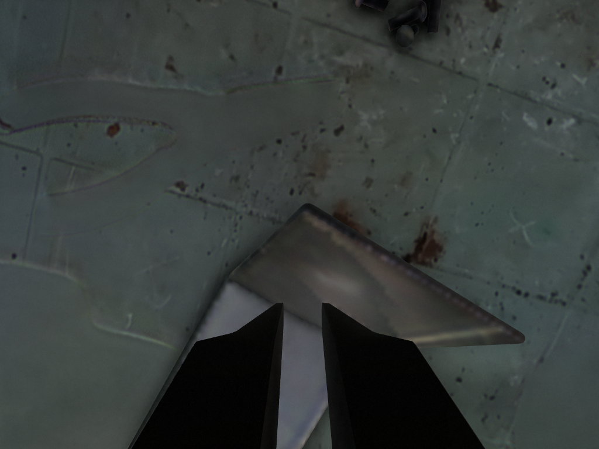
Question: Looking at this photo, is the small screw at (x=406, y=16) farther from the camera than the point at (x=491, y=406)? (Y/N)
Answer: N

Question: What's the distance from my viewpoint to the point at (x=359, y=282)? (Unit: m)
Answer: Approximately 0.121m.

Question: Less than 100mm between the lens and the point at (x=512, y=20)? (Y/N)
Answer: N

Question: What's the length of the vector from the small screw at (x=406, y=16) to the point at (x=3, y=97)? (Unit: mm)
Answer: The distance is about 189mm.

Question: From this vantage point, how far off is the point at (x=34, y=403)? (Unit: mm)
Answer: Roughly 183mm.

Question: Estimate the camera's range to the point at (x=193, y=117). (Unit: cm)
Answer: Looks like 15.9cm.

